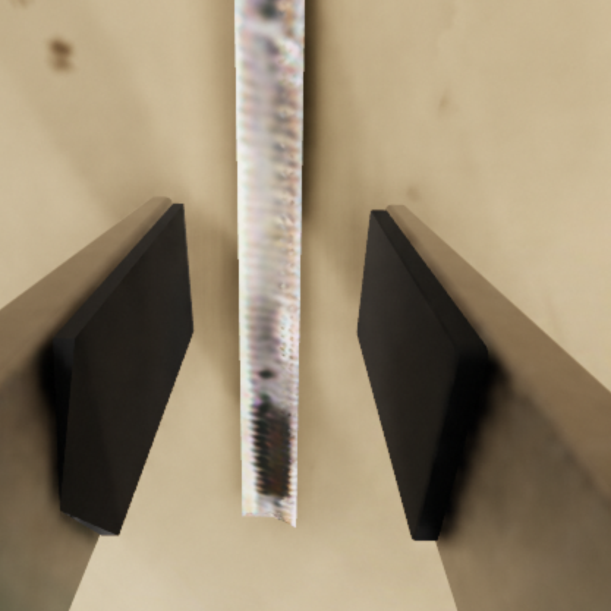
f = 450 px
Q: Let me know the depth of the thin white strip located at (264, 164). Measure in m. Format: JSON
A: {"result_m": 0.090}
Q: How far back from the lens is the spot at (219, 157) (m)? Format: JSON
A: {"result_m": 0.098}
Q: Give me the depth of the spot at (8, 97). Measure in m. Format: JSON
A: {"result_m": 0.092}
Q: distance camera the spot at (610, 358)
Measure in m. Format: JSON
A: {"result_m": 0.115}
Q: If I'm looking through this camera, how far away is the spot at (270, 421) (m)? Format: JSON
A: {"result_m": 0.111}
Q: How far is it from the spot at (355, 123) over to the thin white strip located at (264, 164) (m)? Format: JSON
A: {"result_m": 0.022}
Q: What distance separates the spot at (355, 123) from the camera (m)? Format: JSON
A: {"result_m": 0.097}
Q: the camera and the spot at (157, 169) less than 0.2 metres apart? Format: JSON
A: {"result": true}
